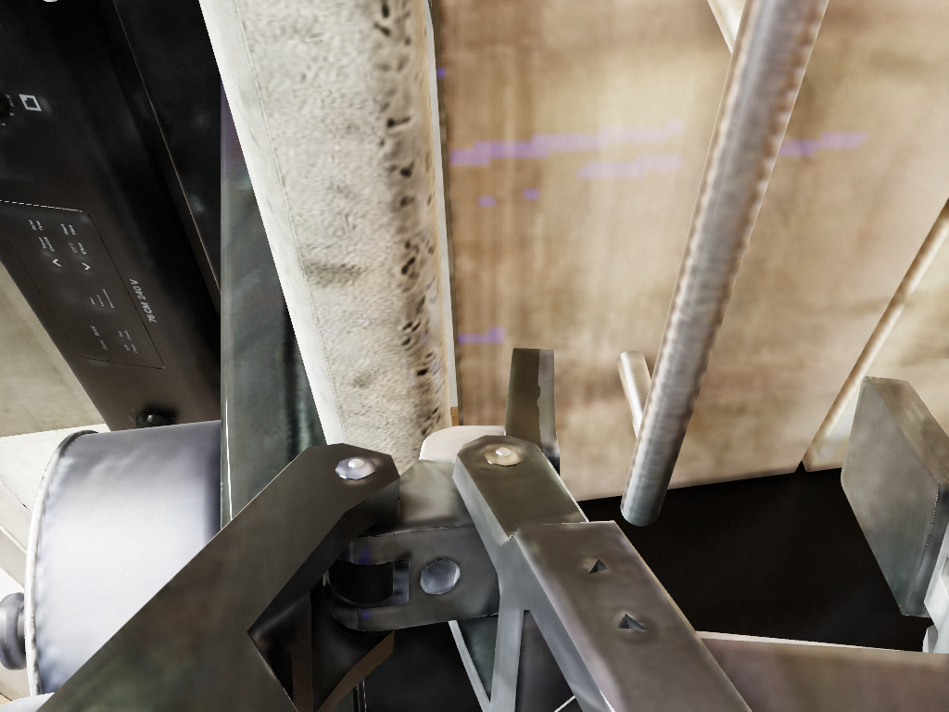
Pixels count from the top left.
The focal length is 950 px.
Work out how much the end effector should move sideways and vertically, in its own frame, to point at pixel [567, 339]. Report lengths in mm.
20 mm to the left, then 28 mm down
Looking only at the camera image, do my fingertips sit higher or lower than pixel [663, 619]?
higher
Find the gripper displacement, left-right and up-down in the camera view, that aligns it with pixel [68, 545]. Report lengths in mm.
228 mm to the left, then 164 mm down
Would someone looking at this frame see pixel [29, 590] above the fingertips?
no
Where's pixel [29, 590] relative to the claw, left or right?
left
